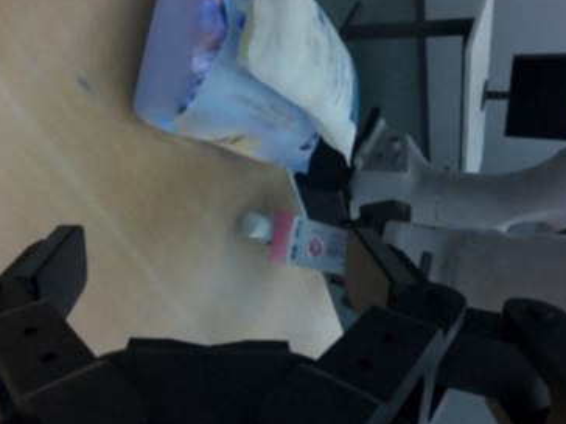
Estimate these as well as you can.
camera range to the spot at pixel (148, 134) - 0.357 m.
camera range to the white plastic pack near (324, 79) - 0.329 m.
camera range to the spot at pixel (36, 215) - 0.276 m.
